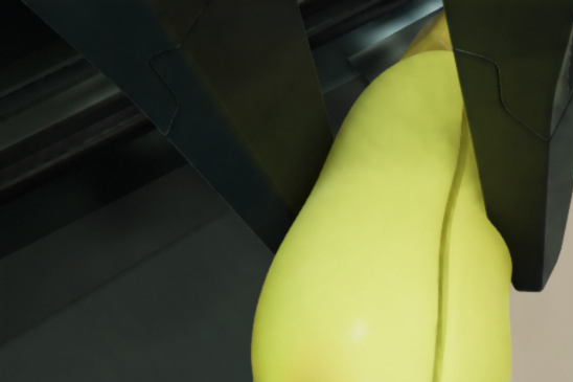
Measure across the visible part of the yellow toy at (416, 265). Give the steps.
Actual size ~ 3.3 cm
Edge pixels: (271, 265), (512, 265)
Size in pixels = 512 - 271 = 241 px
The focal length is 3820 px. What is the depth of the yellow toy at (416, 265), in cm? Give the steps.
Depth = focal length * actual size / size in pixels = 3820 * 3.3 / 241 = 52.3 cm
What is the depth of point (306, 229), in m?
0.50
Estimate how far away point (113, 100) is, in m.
0.82
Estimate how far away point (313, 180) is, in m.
0.53
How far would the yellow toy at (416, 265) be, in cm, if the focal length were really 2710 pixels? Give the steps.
Depth = focal length * actual size / size in pixels = 2710 * 3.3 / 241 = 37.1 cm
